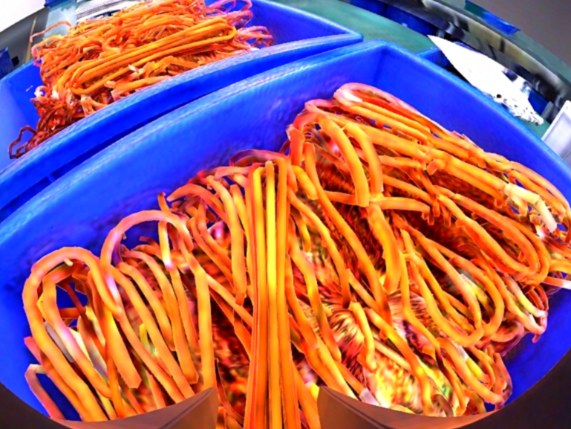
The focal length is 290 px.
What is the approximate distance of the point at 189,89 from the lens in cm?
20.8

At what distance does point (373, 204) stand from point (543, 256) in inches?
5.77

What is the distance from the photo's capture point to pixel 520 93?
497mm

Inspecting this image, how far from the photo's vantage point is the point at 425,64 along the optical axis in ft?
0.828

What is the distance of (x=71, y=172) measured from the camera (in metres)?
0.133

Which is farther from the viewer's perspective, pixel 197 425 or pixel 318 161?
pixel 318 161

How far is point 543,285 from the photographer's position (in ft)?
0.547

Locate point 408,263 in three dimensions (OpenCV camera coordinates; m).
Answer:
(0.088, 0.034, 0.192)

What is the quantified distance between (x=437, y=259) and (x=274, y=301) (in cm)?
11.9

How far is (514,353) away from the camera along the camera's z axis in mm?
183

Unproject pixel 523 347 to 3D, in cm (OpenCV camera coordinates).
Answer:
(21.6, 11.2, 17.8)

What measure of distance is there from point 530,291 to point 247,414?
21.4 centimetres

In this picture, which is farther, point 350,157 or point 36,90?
point 36,90

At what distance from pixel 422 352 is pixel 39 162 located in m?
0.296

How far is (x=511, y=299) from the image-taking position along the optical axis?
15.1 centimetres

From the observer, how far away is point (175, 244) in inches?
7.41

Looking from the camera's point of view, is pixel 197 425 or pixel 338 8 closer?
pixel 197 425

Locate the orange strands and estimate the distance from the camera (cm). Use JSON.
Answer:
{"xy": [353, 100], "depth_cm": 22.1}
